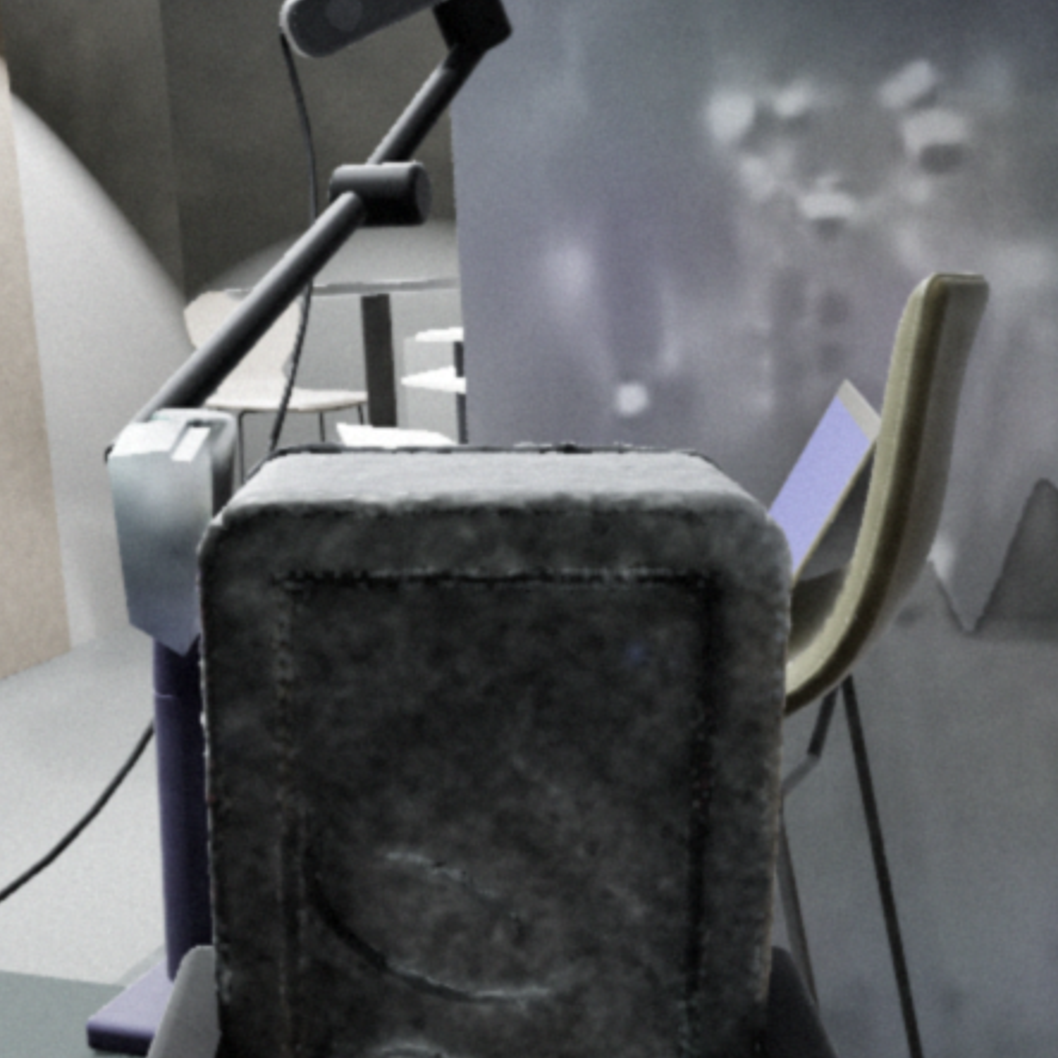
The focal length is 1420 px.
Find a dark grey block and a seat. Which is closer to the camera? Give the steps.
Dark grey block: pixel (452, 977), depth ≈ 12.8 cm
Seat: pixel (937, 330), depth ≈ 85.6 cm
Compare the depths: 12.8 < 85.6
Closer to the camera: dark grey block
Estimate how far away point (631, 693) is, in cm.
12.2
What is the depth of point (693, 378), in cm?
135.9
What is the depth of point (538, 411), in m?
1.421
